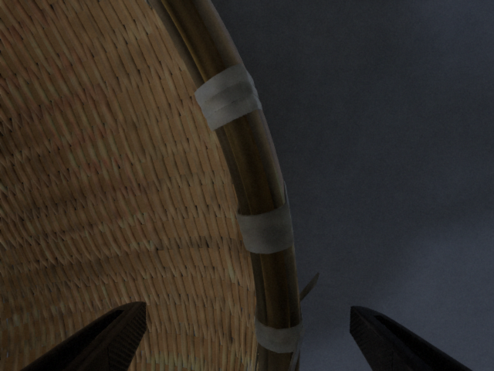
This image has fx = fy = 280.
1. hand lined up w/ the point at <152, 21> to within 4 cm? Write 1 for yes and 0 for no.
0
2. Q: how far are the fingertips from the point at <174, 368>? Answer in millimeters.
It measures 93 mm.
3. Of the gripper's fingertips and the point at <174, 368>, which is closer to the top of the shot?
The gripper's fingertips are closer to the top edge than the point at <174, 368>.
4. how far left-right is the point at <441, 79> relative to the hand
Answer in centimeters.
Close to 7.9 cm right.
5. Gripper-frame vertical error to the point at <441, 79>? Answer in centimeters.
The gripper should go 8.6 cm up.
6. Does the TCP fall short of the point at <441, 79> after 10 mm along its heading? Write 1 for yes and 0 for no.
1
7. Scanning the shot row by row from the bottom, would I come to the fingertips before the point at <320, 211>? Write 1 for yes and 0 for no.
1.
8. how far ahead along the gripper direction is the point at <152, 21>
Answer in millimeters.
Around 15 mm to go.
